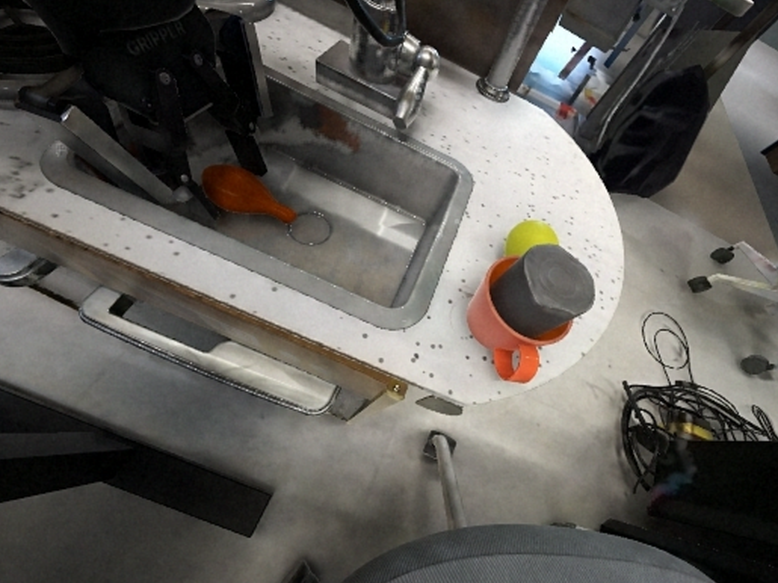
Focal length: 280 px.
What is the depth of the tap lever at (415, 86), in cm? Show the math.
Actual span: about 6.5 cm
Opposite edges: (412, 120), (421, 44)
Span in the image = sqrt((421 - 412)^2 + (120 - 44)^2) = 77 px
Distance from the camera = focal length * actual span / span in the image = 280 * 6.5 / 77 = 23.6 cm
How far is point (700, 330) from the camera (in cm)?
111.4
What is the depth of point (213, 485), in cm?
51.9
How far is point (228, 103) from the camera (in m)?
0.199
